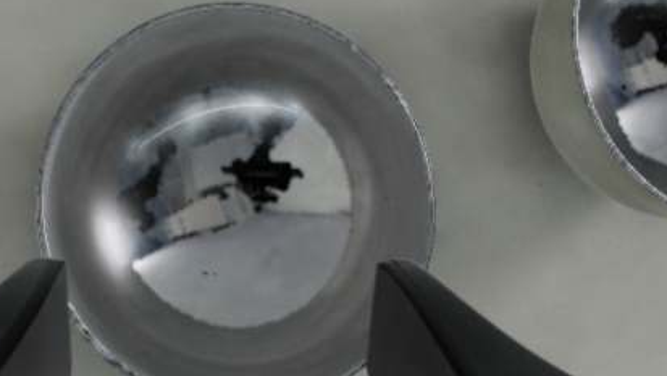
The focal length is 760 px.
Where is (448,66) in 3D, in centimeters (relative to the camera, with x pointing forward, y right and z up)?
(36.0, 5.3, 5.7)

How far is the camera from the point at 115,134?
28.1 centimetres

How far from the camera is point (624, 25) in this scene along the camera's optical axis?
1.239ft

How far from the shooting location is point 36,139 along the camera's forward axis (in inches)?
11.59

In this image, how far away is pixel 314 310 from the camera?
0.298 metres

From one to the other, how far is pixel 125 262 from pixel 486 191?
0.171 m

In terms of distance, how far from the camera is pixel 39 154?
0.965ft

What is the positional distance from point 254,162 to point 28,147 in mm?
92

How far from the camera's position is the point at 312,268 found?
308 millimetres

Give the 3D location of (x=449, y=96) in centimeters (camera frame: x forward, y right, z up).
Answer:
(35.9, 5.4, 4.3)

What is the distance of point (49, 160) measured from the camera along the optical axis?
0.237 meters

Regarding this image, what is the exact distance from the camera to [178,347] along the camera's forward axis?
0.277 meters

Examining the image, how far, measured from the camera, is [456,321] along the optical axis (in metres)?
0.100

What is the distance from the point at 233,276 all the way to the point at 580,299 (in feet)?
0.560

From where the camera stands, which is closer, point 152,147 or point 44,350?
point 44,350

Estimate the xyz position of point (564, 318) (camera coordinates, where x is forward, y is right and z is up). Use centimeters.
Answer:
(36.8, 10.7, -6.1)

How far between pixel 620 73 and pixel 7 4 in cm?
28.4

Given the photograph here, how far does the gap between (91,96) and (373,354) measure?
17.0 centimetres

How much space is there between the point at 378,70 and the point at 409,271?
0.543 ft
